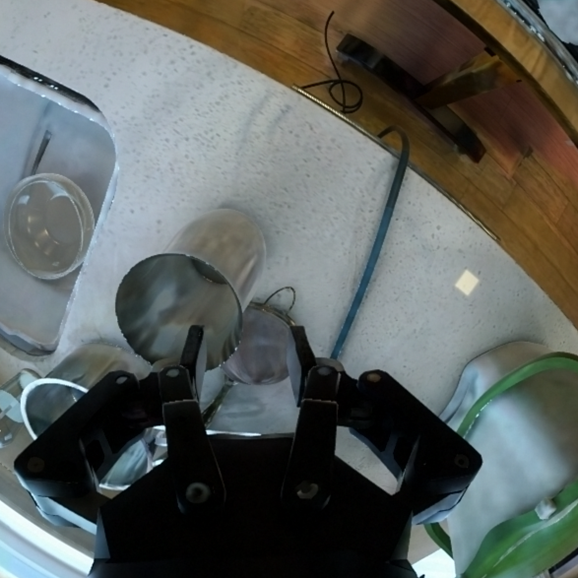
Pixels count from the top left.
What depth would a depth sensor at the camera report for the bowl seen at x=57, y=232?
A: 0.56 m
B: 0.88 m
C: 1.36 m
A

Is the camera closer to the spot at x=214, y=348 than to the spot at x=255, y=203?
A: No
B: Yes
B

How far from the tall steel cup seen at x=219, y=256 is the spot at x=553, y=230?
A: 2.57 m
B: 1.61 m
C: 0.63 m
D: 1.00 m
B

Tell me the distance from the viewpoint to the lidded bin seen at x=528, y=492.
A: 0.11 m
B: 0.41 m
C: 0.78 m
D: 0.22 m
D

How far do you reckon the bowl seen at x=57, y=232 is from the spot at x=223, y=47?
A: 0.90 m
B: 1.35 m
A

